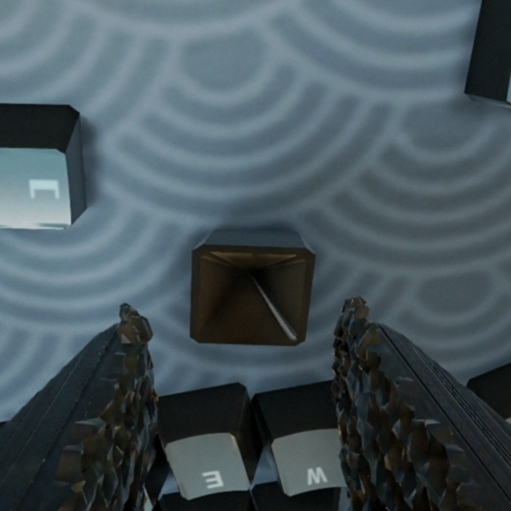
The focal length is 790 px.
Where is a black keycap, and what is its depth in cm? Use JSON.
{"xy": [265, 271], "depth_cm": 12.2}
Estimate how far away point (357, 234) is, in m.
0.12
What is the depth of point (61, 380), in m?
0.07
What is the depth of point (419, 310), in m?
0.13
